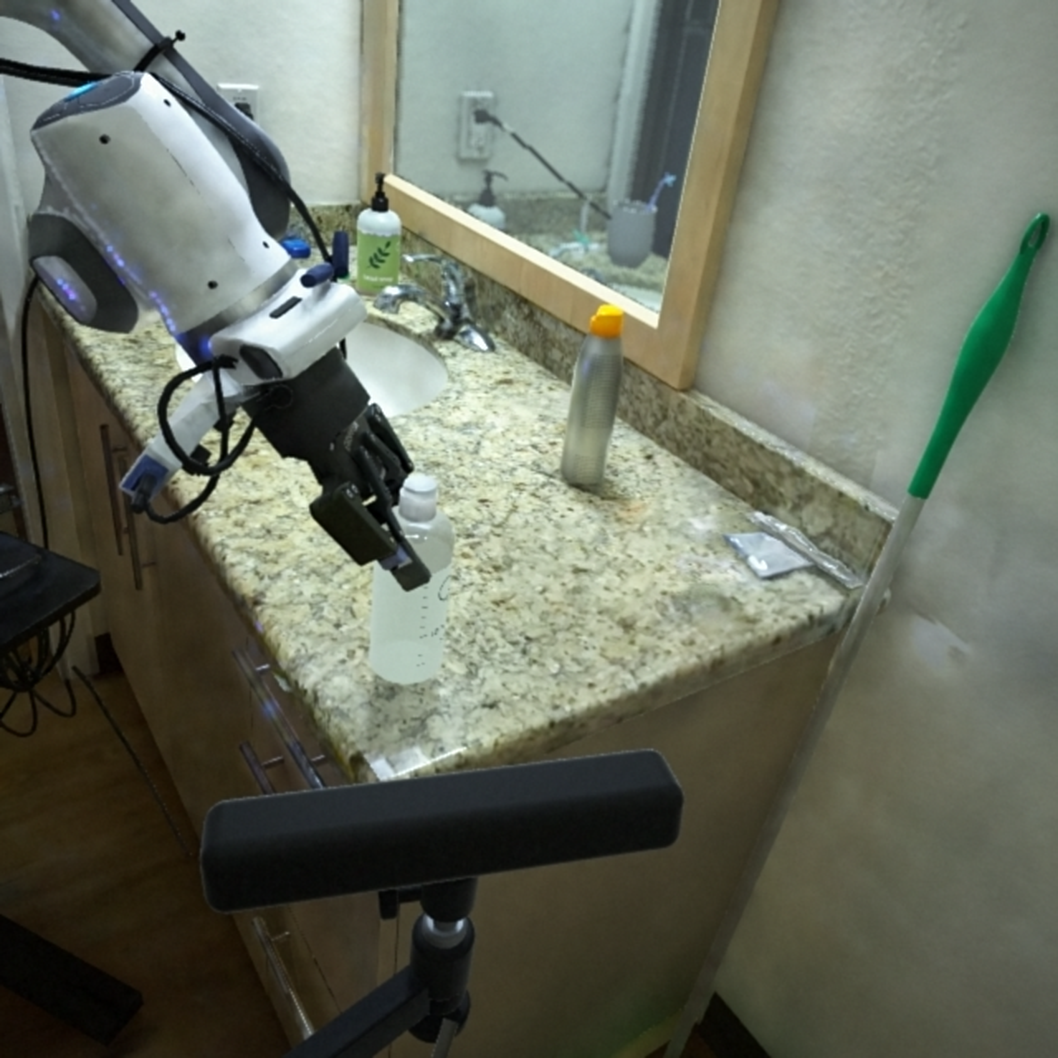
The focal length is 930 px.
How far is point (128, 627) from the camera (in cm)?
159.9
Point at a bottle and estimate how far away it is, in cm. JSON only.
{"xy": [592, 435], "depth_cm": 100.3}
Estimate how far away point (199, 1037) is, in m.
1.291
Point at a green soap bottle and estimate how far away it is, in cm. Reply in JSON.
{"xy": [386, 270], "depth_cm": 145.7}
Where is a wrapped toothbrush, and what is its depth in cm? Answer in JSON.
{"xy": [792, 533], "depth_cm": 97.2}
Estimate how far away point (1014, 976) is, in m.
0.911
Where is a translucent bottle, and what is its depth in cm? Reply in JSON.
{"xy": [415, 624], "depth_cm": 67.0}
